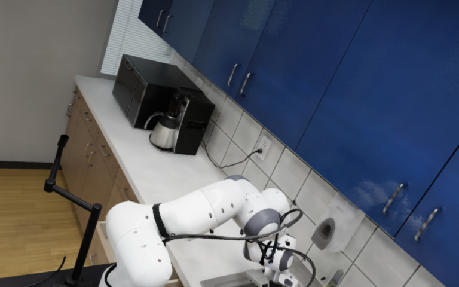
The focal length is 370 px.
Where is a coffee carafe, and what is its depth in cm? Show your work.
Location: (161, 133)
Edges: (157, 145), (162, 112)
Span in pixels = sqrt((162 - 157)^2 + (145 - 112)^2) = 33 px
Actual span: about 20.2 cm
Distance = focal length * actual span / span in pixels = 370 * 20.2 / 33 = 226.5 cm
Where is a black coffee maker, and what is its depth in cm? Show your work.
Location: (187, 130)
Edges: (169, 152), (194, 89)
Span in pixels = sqrt((194 - 169)^2 + (152 - 89)^2) = 68 px
Actual span: about 41.8 cm
Distance = focal length * actual span / span in pixels = 370 * 41.8 / 68 = 227.4 cm
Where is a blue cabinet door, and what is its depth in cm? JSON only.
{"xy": [222, 35], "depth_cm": 178.0}
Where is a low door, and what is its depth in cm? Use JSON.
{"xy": [76, 169], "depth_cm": 268.4}
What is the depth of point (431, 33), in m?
1.013
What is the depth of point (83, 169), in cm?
256.7
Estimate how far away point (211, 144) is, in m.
2.423
